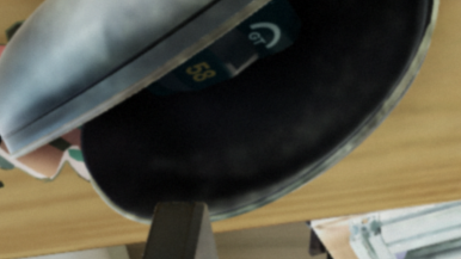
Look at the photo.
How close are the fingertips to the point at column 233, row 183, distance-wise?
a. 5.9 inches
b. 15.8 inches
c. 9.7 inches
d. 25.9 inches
a.
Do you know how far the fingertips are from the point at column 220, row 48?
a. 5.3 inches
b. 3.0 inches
a.
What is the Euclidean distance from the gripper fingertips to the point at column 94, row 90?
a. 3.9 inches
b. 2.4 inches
a.
